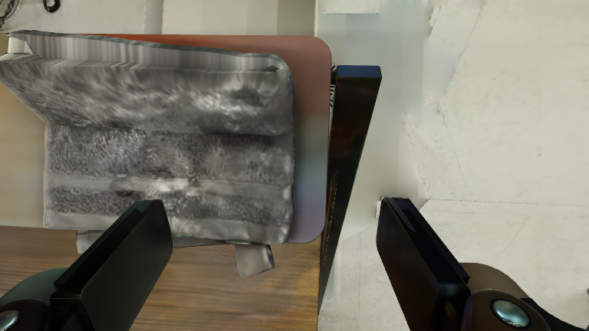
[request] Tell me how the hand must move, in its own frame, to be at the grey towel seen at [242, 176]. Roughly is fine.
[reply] left by 0.03 m / down by 0.03 m / forward by 0.08 m
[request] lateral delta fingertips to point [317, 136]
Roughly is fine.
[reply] right by 0.02 m
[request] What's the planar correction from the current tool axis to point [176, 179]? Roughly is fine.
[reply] left by 0.07 m / down by 0.03 m
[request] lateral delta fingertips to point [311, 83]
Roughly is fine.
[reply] right by 0.02 m
